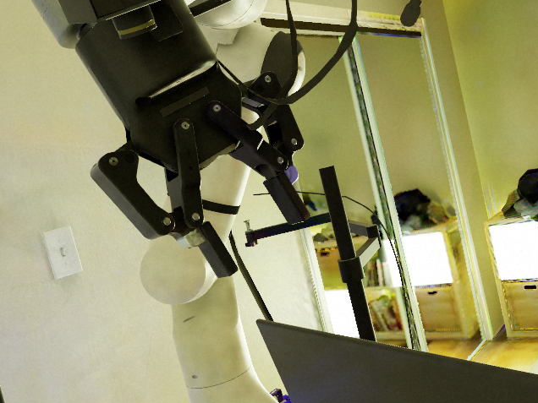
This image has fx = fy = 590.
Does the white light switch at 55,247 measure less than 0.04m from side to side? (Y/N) N.
